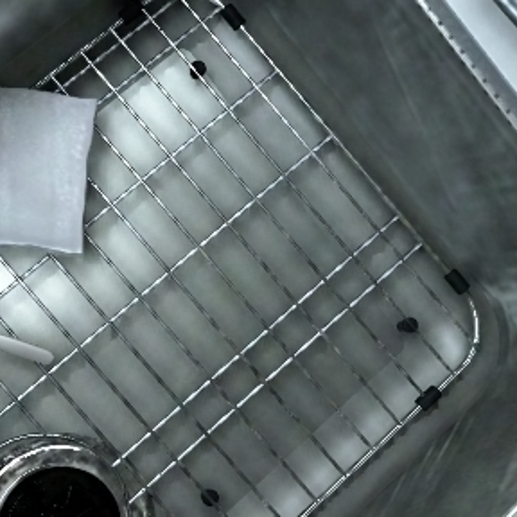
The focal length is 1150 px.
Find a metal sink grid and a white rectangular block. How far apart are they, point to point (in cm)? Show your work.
Metal sink grid: pixel (431, 395), depth ≈ 82.4 cm
White rectangular block: pixel (60, 128), depth ≈ 77.0 cm
Difference in the image plane ≈ 31.6 cm
Depth difference = 82.4 - 77.0 = 5.4 cm
Total distance = √(difference in the image plane² + depth difference²) = √(31.6² + 5.4²) = 32.1 cm
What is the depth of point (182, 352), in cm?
81.9
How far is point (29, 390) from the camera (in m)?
0.77
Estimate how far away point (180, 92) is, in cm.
83.6
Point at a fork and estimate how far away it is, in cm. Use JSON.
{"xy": [6, 343], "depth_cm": 76.4}
